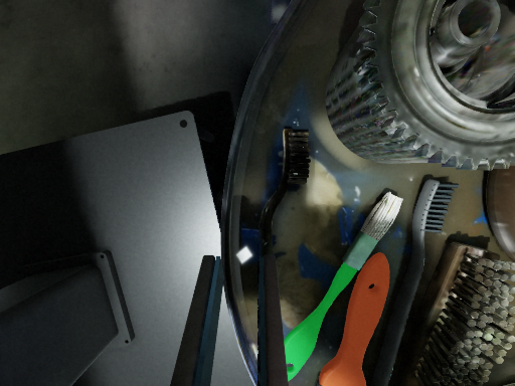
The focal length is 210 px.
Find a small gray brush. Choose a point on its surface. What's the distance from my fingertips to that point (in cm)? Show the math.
Where the fingertips would meet: pixel (239, 266), depth ~ 11.4 cm
Small gray brush: pixel (426, 222), depth ~ 15.1 cm
Forward = object depth - fingertip depth = 15.1 - 11.4 = 3.7 cm
Right of the fingertips ~ 13.0 cm
Down from the fingertips ~ -1.9 cm
Straight-line distance = sqrt(forward**2 + right**2 + down**2) = sqrt(3.7**2 + 13.0**2 + (-1.9)**2) = 13.6 cm
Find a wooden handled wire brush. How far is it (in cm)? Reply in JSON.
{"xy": [452, 298], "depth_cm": 14.3}
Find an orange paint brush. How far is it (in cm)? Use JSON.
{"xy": [343, 367], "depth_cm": 16.0}
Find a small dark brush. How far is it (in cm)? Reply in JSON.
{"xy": [303, 147], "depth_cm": 14.6}
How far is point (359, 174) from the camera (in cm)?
15.4
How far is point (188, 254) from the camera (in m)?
0.363
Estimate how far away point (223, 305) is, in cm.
37.0
